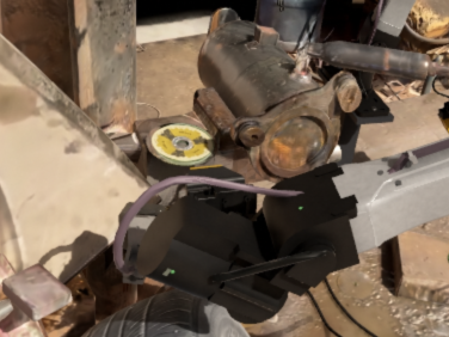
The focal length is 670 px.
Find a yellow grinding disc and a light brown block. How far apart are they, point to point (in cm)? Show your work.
Yellow grinding disc: pixel (196, 136), depth ≈ 81.3 cm
Light brown block: pixel (410, 250), depth ≈ 146.6 cm
Gap across the image ≈ 45.9 cm
Depth gap = 146.6 - 81.3 = 65.3 cm
Straight-line distance = √(gap across the image² + depth gap²) = √(45.9² + 65.3²) = 79.8 cm
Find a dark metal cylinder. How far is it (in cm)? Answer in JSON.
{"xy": [238, 66], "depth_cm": 83.8}
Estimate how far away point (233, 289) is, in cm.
54.4
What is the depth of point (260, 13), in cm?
255.9
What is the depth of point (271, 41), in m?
0.853
